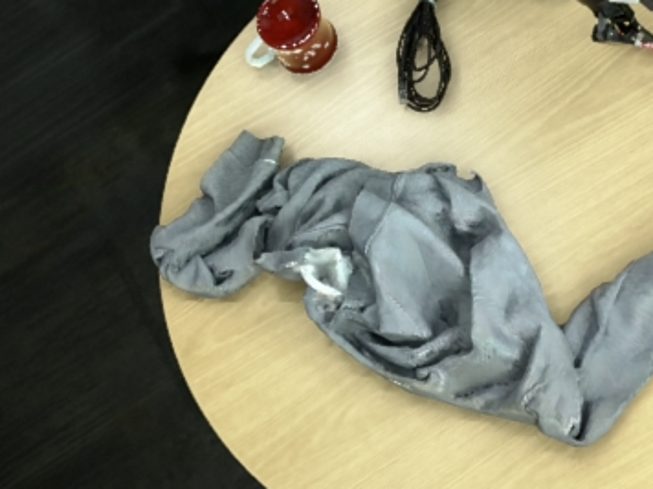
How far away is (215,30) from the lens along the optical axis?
2.865 m

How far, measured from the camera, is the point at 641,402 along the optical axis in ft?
5.528

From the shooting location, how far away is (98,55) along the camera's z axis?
292.9cm

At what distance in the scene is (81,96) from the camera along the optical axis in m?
2.915

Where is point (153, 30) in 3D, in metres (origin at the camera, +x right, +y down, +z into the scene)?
(-0.368, -0.456, 2.907)

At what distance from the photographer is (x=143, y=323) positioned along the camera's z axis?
274.0 cm

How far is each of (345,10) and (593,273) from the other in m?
0.533

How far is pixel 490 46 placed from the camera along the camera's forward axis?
187.0 centimetres

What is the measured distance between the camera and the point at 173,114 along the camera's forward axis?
2.842 m

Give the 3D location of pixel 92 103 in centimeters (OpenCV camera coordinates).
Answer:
(-49.4, -29.9, 290.2)

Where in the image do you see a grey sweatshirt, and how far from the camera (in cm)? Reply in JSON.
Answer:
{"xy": [386, 244], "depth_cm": 173.3}

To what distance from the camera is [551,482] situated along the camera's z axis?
1.690 m

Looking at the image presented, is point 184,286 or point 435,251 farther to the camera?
point 184,286

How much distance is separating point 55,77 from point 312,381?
1.374m

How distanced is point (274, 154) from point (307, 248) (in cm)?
18.3

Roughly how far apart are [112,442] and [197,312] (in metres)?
0.894
